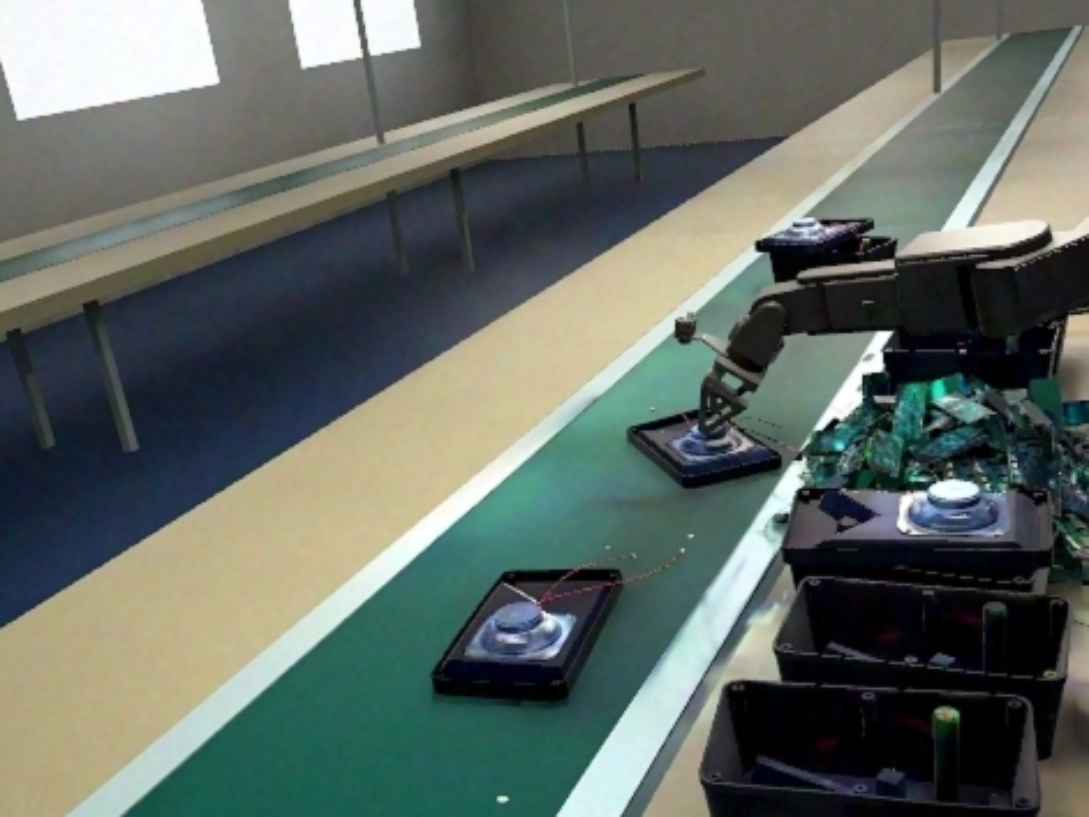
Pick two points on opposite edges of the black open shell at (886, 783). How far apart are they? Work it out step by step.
Physical size: about 23.9 cm
Endpoints: (700, 765), (1042, 799)
Apparent size = sqrt((1042 - 700)^2 + (799 - 765)^2) = 344 px
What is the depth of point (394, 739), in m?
1.130
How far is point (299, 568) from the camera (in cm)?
152.3
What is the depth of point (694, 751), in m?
1.049
